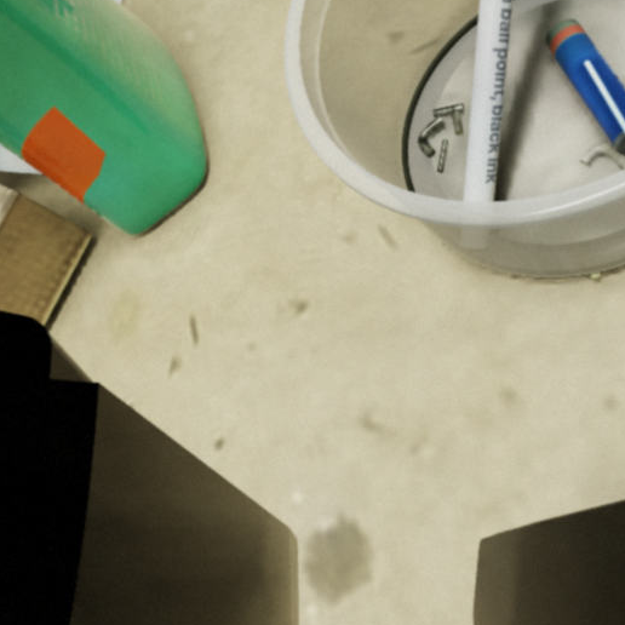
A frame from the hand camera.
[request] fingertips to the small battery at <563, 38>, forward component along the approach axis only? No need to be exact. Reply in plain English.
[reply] In the pointing direction, the distance still to close between the jaws and the small battery is 15 cm.
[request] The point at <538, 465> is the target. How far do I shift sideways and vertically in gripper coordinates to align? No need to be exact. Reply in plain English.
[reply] Aligning the claw with the point at <538, 465> in gripper coordinates takes 5 cm to the right and 5 cm down.
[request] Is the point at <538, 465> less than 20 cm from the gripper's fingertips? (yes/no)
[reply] Yes.
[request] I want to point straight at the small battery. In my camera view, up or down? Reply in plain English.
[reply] For the fingers to point right at the small battery, the wrist-cam view says move up.
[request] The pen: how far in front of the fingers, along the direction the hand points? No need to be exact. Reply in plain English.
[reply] The fingertips would come level with the pen after a forward move of 13 cm.
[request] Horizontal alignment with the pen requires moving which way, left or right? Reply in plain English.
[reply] To center on the pen, the arm must translate right.
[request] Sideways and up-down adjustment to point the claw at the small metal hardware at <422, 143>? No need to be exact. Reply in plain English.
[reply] To line the gripper up with the small metal hardware at <422, 143>, it should move 2 cm to the right and 2 cm up.
